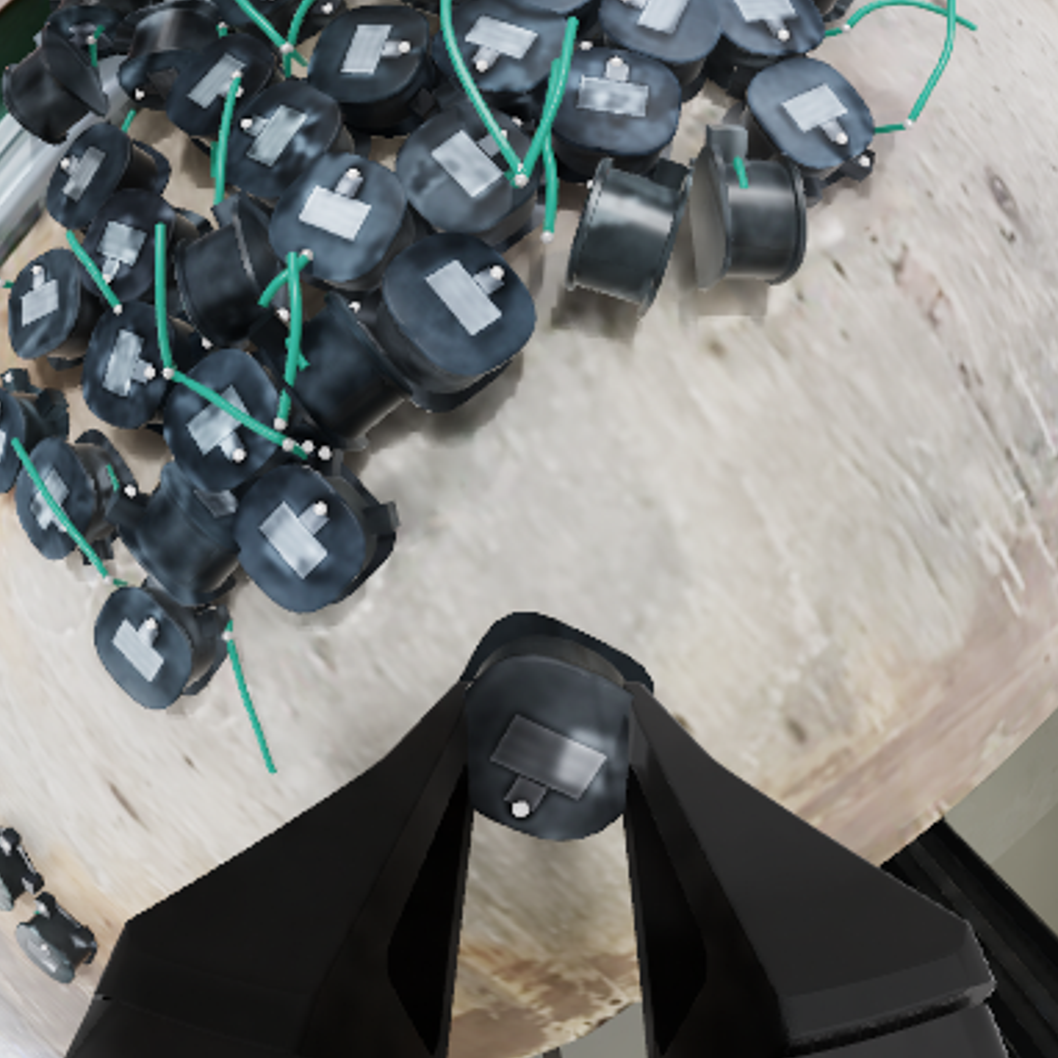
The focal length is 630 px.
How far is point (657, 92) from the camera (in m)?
0.132
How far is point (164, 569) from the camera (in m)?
0.137
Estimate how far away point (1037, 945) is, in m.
0.315
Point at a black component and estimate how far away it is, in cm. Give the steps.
Position in the image: (530, 721)
Edge pixels: (465, 708), (628, 746)
Size in pixels = sqrt((628 - 465)^2 + (746 - 708)^2) = 167 px
Real size ≈ 2.7 cm
Depth = focal length * real size / size in pixels = 630 * 2.7 / 167 = 10.2 cm
